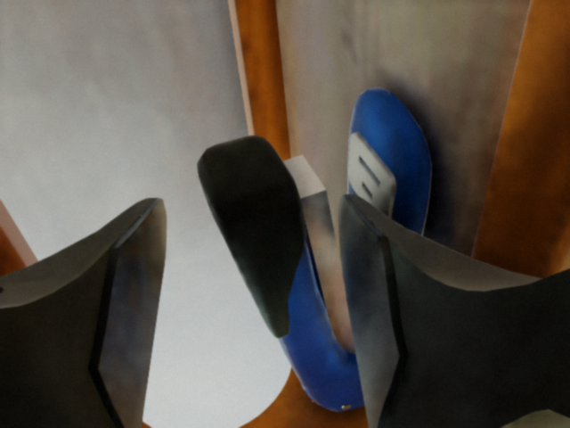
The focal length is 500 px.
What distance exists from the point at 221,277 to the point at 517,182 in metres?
0.276

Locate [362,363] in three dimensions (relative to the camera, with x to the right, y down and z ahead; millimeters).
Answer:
(19, 38, 126)

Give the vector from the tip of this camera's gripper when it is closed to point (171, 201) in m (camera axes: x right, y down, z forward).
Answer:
(-0.058, -0.001, 0.154)

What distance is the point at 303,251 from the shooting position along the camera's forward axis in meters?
0.143

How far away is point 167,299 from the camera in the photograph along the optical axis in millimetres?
344

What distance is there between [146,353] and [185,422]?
0.358m

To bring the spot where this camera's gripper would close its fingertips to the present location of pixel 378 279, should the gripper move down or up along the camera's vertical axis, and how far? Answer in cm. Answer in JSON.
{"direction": "down", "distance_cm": 2.1}

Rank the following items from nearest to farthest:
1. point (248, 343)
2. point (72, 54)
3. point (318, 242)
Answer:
1. point (318, 242)
2. point (72, 54)
3. point (248, 343)

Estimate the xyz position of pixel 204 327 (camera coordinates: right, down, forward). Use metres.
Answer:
(-0.061, 0.086, 0.376)

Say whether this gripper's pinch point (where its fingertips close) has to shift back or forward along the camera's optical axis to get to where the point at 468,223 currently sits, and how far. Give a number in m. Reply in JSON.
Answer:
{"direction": "back", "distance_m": 0.022}

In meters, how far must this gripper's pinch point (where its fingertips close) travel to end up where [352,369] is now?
0.097

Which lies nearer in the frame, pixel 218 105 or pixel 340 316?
pixel 340 316

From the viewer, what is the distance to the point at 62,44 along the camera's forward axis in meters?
0.227

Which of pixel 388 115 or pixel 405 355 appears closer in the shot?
pixel 405 355

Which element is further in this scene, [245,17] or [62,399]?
[245,17]

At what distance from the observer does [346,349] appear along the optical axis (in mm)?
199

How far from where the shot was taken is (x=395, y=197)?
0.136 metres

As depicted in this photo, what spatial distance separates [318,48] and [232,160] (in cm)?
7.0

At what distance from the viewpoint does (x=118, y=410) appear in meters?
0.101

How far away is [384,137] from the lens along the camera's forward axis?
13.4cm

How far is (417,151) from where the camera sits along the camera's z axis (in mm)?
125

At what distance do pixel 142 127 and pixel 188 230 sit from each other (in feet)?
0.253

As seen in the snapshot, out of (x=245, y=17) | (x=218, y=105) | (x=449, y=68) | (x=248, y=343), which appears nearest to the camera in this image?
(x=449, y=68)

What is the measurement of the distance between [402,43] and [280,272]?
7.0 cm

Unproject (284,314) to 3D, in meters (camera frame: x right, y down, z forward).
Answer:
(0.000, 0.032, 0.158)

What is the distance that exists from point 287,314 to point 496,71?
9.5 centimetres

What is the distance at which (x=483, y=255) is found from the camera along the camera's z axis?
0.112 metres
